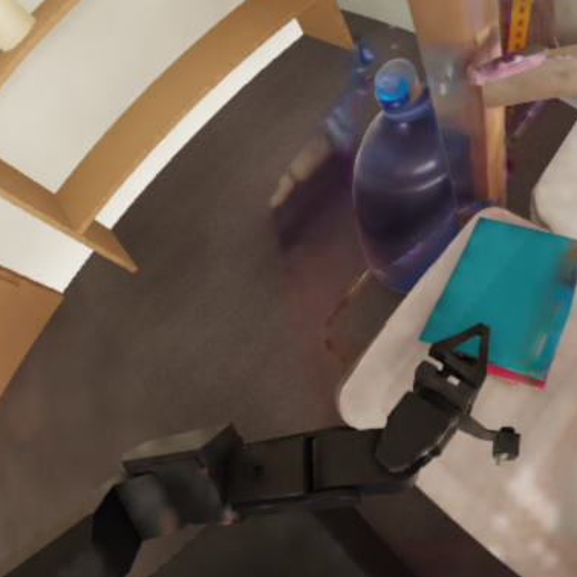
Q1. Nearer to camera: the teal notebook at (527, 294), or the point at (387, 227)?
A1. teal notebook at (527, 294)

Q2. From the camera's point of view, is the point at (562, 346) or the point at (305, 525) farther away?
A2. point at (305, 525)

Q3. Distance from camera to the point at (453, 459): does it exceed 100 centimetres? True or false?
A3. false

